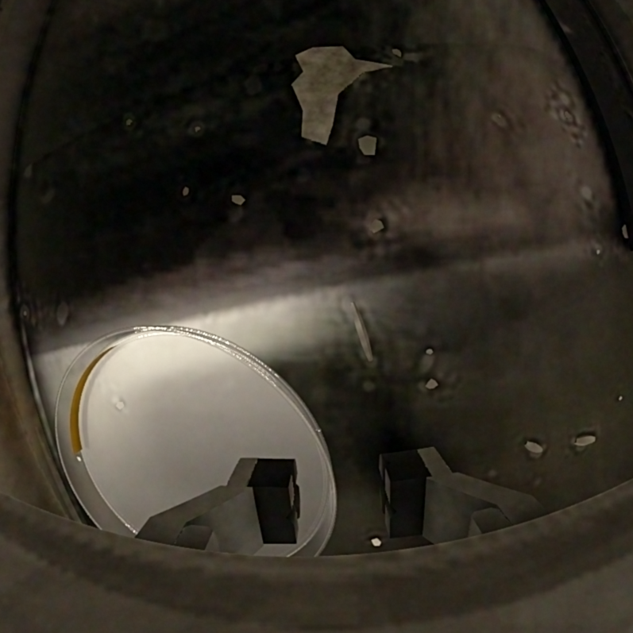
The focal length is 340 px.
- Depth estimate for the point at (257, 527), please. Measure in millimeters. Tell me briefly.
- About 69 mm from the camera.
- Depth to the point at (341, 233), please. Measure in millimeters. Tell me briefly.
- It's roughly 89 mm from the lens.
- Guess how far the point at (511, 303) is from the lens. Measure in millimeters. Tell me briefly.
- Roughly 87 mm from the viewpoint.
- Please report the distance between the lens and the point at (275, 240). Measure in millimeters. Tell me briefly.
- I'd say 90 mm.
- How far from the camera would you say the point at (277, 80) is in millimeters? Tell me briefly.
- 85 mm, roughly.
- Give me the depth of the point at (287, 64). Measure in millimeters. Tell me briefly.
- Close to 84 mm.
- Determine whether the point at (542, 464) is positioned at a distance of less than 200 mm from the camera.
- yes
